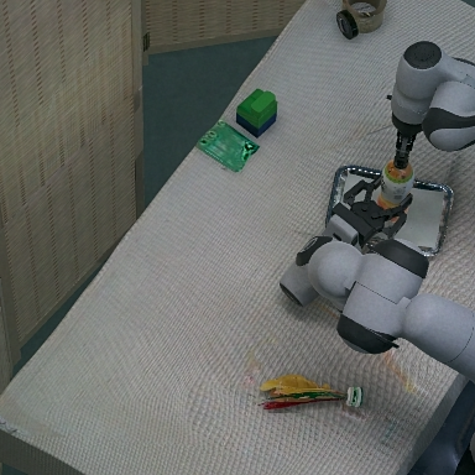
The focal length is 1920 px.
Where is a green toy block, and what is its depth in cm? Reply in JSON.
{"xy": [255, 103], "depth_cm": 412.1}
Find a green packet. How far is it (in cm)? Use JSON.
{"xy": [224, 139], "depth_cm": 417.5}
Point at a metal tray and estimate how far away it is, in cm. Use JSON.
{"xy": [443, 187], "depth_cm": 414.0}
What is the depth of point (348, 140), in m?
4.20
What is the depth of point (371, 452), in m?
3.83
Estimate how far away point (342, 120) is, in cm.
422.8
